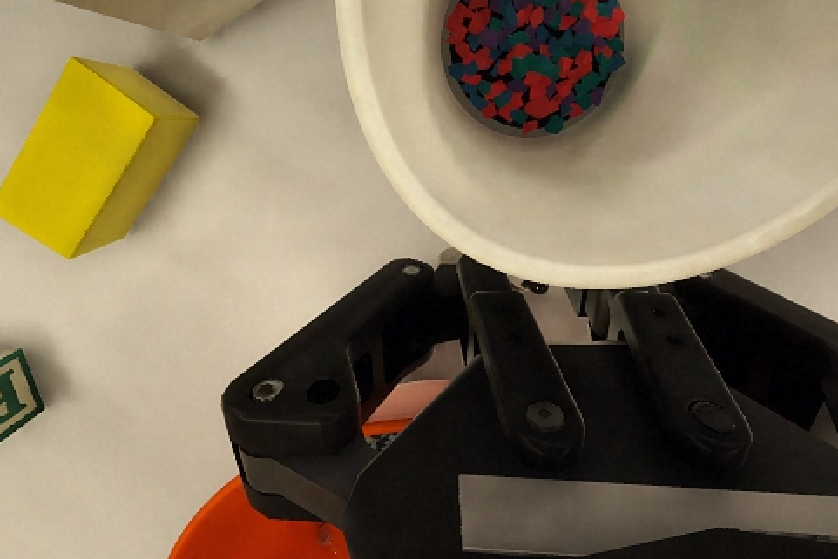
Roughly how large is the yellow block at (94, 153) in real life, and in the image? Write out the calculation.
Actual size ≈ 6.4 cm
Endpoints: (39, 241), (143, 76)
Size in pixels = √((143 - 39)² + (241 - 76)²) = 195 px
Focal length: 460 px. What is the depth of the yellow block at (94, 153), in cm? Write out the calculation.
Distance = focal length × actual size / size in pixels = 460 × 6.4 / 195 = 15.1 cm
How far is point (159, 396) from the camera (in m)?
0.196
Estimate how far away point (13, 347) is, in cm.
19.1
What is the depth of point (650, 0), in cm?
13.0
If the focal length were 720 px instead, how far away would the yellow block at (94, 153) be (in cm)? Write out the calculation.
Distance = focal length × actual size / size in pixels = 720 × 6.4 / 195 = 23.6 cm
